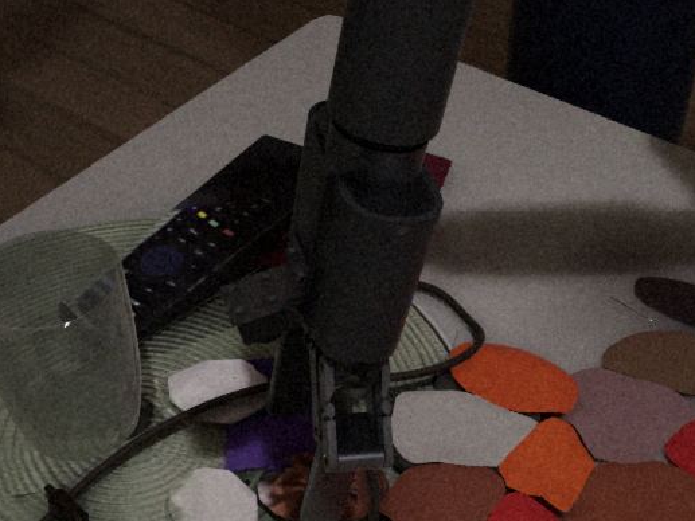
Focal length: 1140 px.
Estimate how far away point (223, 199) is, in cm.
78.5
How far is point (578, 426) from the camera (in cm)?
66.4
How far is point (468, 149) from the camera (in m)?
0.867
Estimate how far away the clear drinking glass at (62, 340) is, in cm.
63.3
